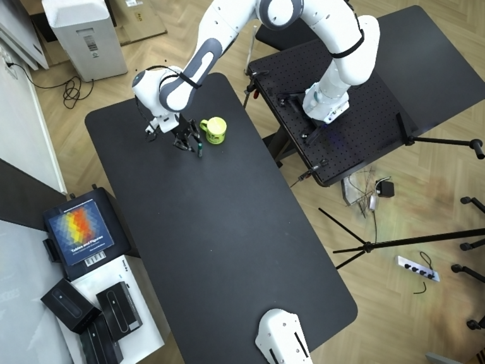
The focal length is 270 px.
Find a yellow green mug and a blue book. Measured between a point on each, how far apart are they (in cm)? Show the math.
Yellow green mug: at (218, 136), depth ≈ 117.4 cm
Blue book: at (91, 232), depth ≈ 125.6 cm
Difference in the image plane ≈ 73.9 cm
Depth difference = 125.6 - 117.4 = 8.2 cm
Distance = √(difference in the image plane² + depth difference²) = √(73.9² + 8.2²) = 74.4 cm
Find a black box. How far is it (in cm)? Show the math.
Pixel: (74, 310)
Opposite edges: (51, 288), (90, 324)
Size in pixels = √((90 - 51)² + (324 - 288)²) = 53 px
Physical size ≈ 21.3 cm
Depth = focal length × physical size / size in pixels = 270 × 21.3 / 53 = 108.5 cm
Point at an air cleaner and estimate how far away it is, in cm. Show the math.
Pixel: (71, 28)
Opposite edges: (61, 44), (113, 26)
Size in pixels = √((113 - 61)² + (44 - 26)²) = 55 px
Physical size ≈ 34.0 cm
Depth = focal length × physical size / size in pixels = 270 × 34.0 / 55 = 166.9 cm
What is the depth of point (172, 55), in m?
2.254
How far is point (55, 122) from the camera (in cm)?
191.7
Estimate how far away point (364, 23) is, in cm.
87.6
